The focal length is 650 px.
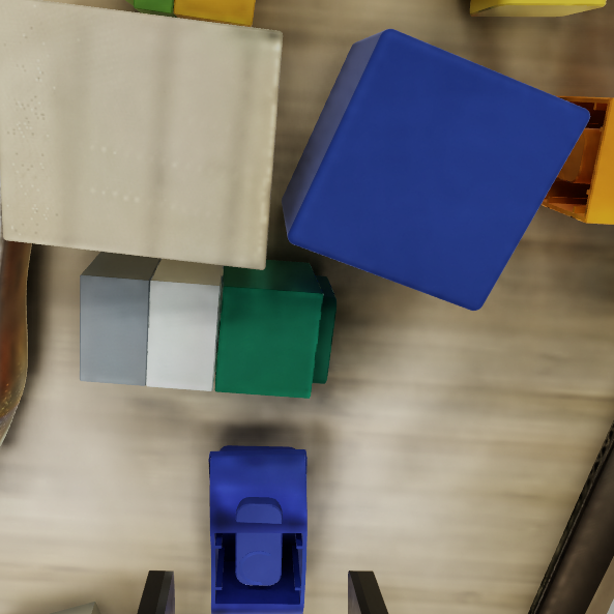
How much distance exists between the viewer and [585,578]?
0.818ft

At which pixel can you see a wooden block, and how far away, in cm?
(167,104), 13.9 cm

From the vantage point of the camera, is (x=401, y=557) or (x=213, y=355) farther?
(x=401, y=557)

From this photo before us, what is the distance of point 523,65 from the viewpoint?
0.639ft

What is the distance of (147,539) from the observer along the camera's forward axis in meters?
0.237

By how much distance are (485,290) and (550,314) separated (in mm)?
71

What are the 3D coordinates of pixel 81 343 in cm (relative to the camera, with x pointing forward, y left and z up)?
(17.6, 6.3, -1.0)

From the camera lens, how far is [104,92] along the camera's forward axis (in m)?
0.137

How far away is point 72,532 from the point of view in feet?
0.765

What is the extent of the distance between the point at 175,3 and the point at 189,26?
22 millimetres

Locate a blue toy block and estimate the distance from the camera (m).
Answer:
[464, 159], 0.150 m

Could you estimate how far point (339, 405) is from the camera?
0.226m

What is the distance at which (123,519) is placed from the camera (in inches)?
9.18

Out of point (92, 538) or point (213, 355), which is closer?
point (213, 355)

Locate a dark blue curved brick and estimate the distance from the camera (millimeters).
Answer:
[266,512], 206 millimeters

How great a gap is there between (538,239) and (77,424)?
0.538ft

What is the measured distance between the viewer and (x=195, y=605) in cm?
24.8

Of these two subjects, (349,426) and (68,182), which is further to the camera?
(349,426)

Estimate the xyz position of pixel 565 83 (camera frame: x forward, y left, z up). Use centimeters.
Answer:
(19.8, -7.5, 6.6)

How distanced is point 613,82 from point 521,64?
0.028 m
